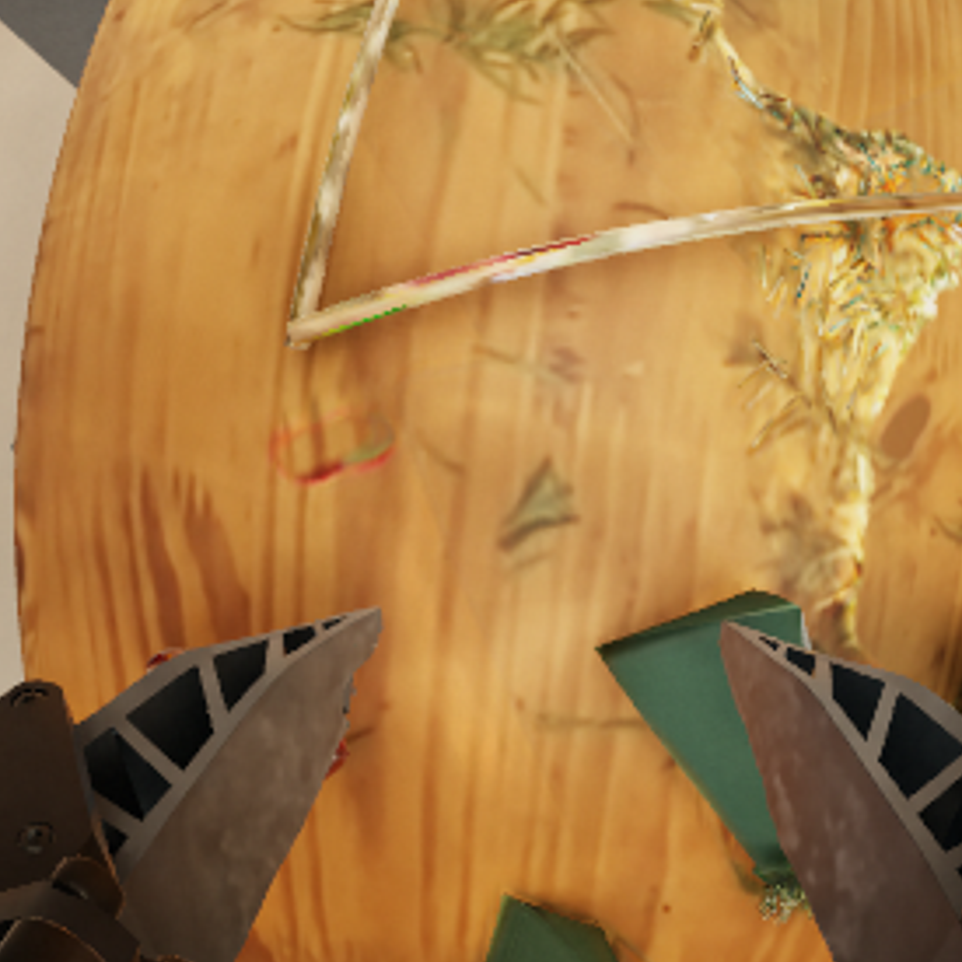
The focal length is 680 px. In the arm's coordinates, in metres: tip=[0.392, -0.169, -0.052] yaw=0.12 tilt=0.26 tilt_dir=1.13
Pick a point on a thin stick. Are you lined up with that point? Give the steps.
Thin stick: at (439, 288)
Where the gripper would land: (528, 576)
Offset right in the picture ≈ -0.022 m
Offset up in the picture ≈ 0.065 m
Picture right, in the arm's axes = (cos(yaw), sin(yaw)) = (cos(0.12), sin(0.12)) = (0.993, 0.120)
Picture up, in the arm's axes = (-sin(yaw), cos(yaw)) = (-0.120, 0.993)
Move = offset right · picture right + offset up · picture up = -0.022 · (0.993, 0.120) + 0.065 · (-0.120, 0.993) = (-0.030, 0.062) m
Goal = tip + move = (0.392, -0.169) + (-0.030, 0.062) = (0.362, -0.107) m
Distance to move = √((-0.030)² + 0.062²) = 0.069 m
Lined up (within 0.02 m)? 0.069 ≥ 0.02, so no
